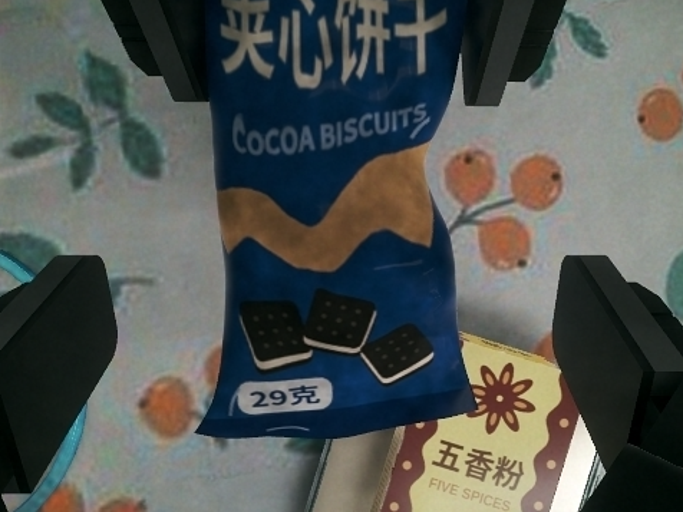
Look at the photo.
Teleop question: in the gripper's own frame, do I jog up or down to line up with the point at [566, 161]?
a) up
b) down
b
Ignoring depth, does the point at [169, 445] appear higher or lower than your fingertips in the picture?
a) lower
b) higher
a
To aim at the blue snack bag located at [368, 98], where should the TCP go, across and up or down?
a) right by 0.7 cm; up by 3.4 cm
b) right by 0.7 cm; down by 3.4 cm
a
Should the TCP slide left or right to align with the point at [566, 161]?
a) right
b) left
a
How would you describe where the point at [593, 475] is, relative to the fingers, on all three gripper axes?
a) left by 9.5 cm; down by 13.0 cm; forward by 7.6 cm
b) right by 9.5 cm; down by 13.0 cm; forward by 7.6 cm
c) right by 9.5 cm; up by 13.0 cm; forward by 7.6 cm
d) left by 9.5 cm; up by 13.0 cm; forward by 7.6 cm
b
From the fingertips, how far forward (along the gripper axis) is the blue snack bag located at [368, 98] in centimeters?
1.3 cm
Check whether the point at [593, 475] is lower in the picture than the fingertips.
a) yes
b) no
a
